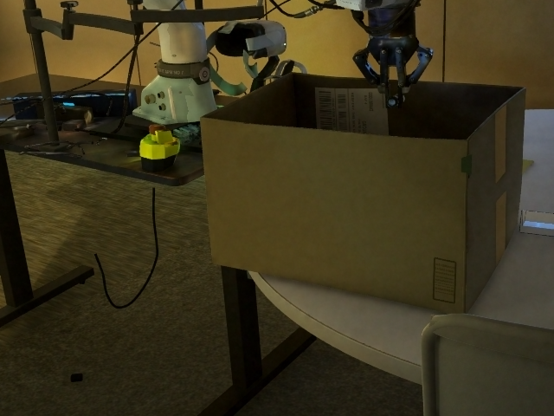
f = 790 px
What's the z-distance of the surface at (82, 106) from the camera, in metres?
2.1
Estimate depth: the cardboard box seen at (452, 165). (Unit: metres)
1.1
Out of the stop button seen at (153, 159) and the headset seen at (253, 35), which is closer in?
stop button
